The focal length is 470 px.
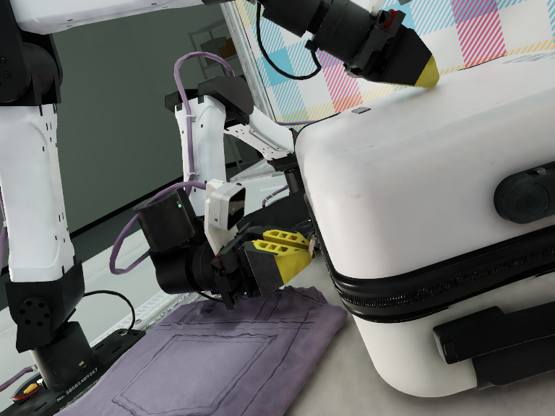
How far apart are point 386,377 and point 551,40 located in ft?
2.928

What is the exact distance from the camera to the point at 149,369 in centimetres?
52.5

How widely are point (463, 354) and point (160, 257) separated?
38.5 centimetres

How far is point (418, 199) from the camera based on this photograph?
312mm

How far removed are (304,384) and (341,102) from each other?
94.7 cm

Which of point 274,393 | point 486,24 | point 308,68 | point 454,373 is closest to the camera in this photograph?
point 454,373

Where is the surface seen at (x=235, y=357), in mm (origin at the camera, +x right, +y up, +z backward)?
(-44, -155, -487)

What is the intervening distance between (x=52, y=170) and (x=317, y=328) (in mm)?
337

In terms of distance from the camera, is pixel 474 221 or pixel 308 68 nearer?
pixel 474 221

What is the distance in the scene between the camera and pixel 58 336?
0.566 metres

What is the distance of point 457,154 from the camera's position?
0.308 metres

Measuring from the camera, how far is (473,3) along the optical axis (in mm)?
1007

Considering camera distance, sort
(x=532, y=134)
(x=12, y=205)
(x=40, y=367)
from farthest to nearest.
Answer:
(x=40, y=367), (x=12, y=205), (x=532, y=134)

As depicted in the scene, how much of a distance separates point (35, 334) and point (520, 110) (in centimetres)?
53.6

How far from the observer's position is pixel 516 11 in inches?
38.28

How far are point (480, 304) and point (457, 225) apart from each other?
0.062 metres

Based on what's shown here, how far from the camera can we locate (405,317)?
1.081ft

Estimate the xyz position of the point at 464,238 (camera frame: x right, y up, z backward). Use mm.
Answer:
(127, -21, -320)

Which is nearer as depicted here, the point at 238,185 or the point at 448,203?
the point at 448,203

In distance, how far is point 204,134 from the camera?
67.2 cm

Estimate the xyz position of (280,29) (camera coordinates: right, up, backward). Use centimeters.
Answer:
(0.7, 48.3, -127.4)

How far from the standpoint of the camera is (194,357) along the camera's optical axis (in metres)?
0.517
